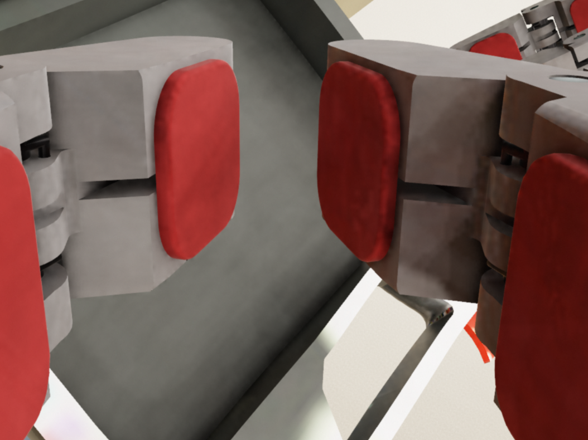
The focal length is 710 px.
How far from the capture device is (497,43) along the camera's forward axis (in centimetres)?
45.1

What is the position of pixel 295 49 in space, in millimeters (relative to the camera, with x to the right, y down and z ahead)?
(1, -107, 445)

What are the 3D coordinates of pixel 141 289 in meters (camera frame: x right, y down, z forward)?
(-0.024, 0.011, 0.109)

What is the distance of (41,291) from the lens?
0.075 meters

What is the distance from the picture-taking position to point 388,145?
10.4 cm

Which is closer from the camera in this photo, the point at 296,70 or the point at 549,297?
the point at 549,297

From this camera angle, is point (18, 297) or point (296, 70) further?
point (296, 70)

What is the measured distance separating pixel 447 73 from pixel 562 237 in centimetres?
4.4

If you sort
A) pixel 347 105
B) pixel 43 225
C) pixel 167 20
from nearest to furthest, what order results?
pixel 43 225 < pixel 347 105 < pixel 167 20

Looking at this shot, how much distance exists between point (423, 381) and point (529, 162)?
0.291 meters

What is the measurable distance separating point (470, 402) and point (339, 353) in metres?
0.326

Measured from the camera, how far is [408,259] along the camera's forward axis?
0.108 metres

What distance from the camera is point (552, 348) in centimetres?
6.6

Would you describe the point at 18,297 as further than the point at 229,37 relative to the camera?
No

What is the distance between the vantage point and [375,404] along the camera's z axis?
0.352m

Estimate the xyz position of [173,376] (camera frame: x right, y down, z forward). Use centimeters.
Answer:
(-5.4, 7.0, 31.5)

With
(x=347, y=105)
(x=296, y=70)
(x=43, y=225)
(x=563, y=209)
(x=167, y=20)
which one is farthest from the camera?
(x=296, y=70)

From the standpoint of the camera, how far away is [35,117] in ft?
0.286

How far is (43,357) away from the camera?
7.6 centimetres

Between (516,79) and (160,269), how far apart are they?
6.0 centimetres

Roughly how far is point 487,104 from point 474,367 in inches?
67.79

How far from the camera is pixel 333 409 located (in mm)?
1548

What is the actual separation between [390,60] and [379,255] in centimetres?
3.1
